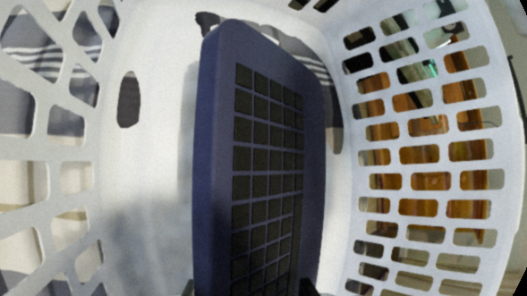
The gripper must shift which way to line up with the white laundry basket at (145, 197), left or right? left
